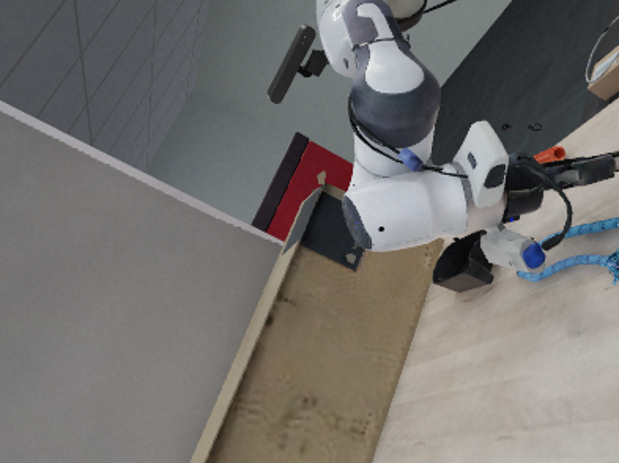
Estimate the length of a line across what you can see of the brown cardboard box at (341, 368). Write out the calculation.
True size ≈ 35.4 cm
Endpoints: (247, 328), (395, 391)
Size in the image = √((395 - 247)² + (391 - 328)²) = 161 px
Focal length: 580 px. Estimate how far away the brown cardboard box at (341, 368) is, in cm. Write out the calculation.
Depth = focal length × true size / size in the image = 580 × 35.4 / 161 = 127.5 cm
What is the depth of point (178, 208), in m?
1.823
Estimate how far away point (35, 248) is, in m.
1.647
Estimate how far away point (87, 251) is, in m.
1.695
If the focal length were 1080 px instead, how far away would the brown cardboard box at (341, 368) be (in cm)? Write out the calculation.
Depth = focal length × true size / size in the image = 1080 × 35.4 / 161 = 237.5 cm
